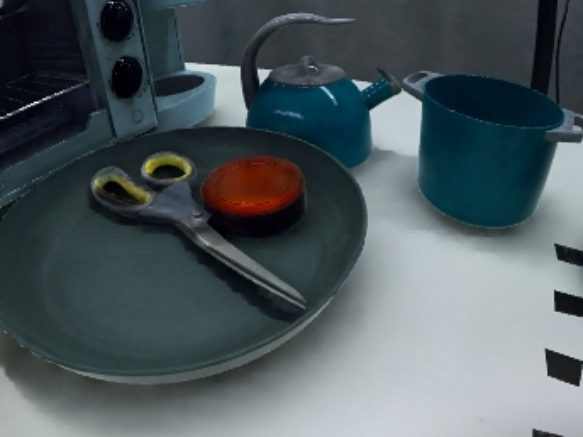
**Question:** Depth reading at the scissors at 173,205?
Options: 275 millimetres | 182 millimetres
**Answer:** 275 millimetres

**Question:** What is the direct line distance between the scissors at 173,205 and the red disc at 244,200?
Options: 16 millimetres | 53 millimetres | 24 millimetres | 36 millimetres
**Answer:** 53 millimetres

**Question:** How far is the spot at pixel 490,371 to the teal kettle at 273,104?
Options: 127 millimetres | 64 millimetres | 32 millimetres | 255 millimetres
**Answer:** 255 millimetres

**Question:** Determine the distance from the deep teal pot at 463,158 to the spot at pixel 439,244.
Options: 59 millimetres | 117 millimetres | 30 millimetres
**Answer:** 59 millimetres

